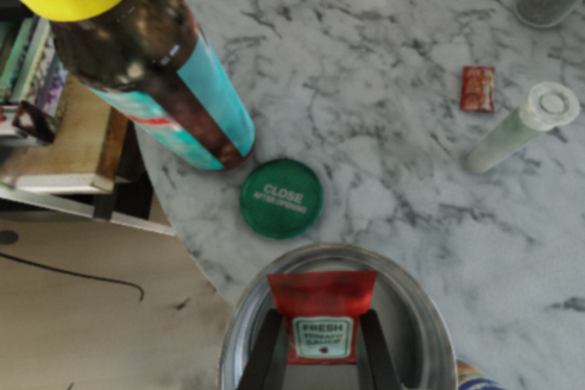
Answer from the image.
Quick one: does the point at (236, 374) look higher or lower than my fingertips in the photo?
Lower

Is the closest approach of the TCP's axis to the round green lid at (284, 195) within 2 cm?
No

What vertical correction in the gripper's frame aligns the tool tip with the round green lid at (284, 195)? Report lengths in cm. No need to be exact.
Up: 2 cm

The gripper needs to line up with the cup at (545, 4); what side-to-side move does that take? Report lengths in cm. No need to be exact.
Right: 26 cm

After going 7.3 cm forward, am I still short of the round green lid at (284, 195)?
Yes

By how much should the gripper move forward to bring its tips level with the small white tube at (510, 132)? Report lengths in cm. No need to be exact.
12 cm

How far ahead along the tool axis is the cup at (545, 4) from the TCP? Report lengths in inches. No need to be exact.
10 in

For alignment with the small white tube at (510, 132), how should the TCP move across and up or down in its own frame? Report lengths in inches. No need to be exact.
Right: 6 in, then up: 3 in

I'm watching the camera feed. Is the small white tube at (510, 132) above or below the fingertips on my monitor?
Above

